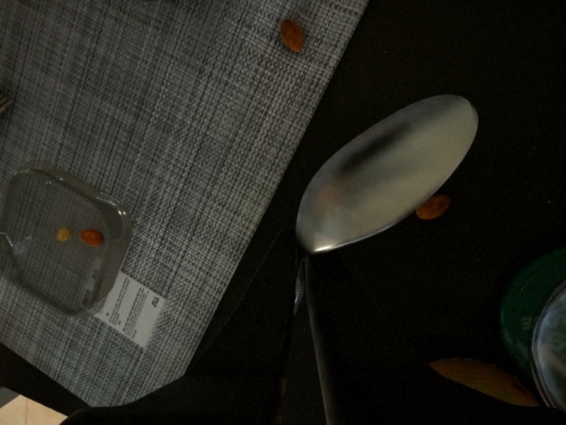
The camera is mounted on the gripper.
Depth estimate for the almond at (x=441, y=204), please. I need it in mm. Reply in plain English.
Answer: I'd say 219 millimetres.
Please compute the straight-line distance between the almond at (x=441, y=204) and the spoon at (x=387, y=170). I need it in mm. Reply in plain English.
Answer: Around 146 millimetres.
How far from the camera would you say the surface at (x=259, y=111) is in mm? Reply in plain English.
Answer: Depth: 240 millimetres.
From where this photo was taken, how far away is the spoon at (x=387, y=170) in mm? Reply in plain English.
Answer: The camera is 87 millimetres from the spoon at (x=387, y=170).
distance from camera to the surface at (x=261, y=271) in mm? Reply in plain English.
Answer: Maybe 101 millimetres.
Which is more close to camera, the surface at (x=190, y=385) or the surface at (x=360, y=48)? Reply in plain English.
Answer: The surface at (x=190, y=385) is closest.
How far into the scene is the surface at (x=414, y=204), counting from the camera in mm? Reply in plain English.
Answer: About 82 millimetres.
